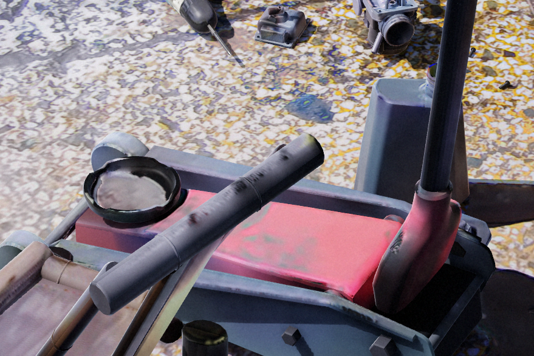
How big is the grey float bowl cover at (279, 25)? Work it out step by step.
True size ≈ 6.3 cm
Edge pixels: (258, 20), (303, 31)
Size in pixels = √((303 − 258)² + (31 − 20)²) = 46 px
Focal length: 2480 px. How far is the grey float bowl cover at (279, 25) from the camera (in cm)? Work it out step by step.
Depth = focal length × true size / size in pixels = 2480 × 6.3 / 46 = 339.7 cm
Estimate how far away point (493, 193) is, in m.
3.000
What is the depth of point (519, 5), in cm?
331.2
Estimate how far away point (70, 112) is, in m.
3.172
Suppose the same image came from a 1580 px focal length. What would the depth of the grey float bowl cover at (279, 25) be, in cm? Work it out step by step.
Depth = focal length × true size / size in pixels = 1580 × 6.3 / 46 = 216.4 cm
